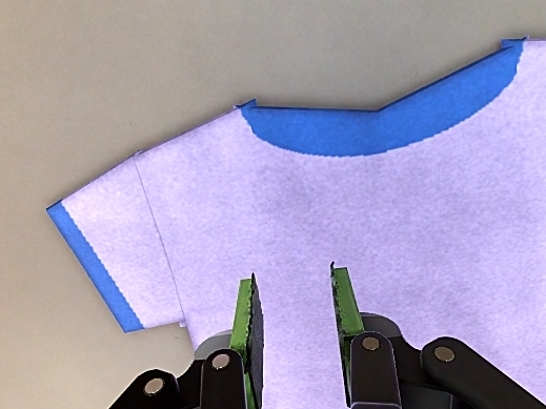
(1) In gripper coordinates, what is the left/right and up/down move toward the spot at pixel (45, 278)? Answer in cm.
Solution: It's 17.2 centimeters left and 5.9 centimeters down in the gripper's frame.
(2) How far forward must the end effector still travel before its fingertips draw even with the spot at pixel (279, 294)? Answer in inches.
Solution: Estimated 3.1 inches.
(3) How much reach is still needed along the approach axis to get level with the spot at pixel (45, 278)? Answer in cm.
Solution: Close to 9.4 centimeters.
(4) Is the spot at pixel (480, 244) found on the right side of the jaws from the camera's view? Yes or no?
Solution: yes
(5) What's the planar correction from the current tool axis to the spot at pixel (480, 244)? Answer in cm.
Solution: Shift 11.9 centimeters right and 2.0 centimeters down.
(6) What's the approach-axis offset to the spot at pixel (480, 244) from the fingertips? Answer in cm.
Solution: 7.2 centimeters more.
